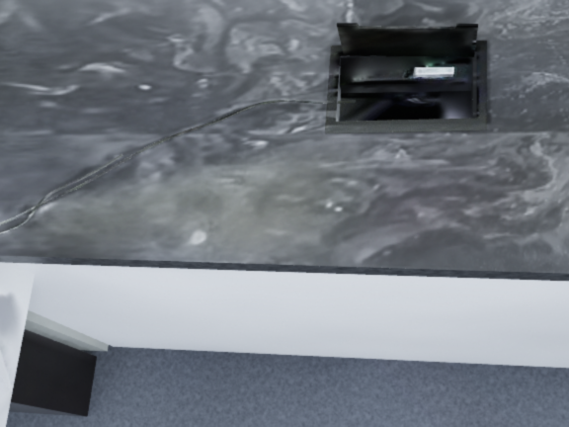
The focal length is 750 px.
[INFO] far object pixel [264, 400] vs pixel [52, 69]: Pixel [264, 400].
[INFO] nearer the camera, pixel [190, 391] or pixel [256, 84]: Pixel [256, 84].
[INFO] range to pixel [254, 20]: 114.9 centimeters.
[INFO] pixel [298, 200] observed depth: 103.6 centimeters.
